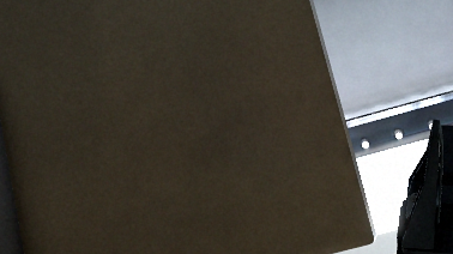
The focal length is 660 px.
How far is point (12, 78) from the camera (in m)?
0.344
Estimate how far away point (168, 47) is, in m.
0.335
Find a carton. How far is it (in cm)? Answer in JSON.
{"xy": [192, 79], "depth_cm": 33.1}
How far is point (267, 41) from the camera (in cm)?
32.8
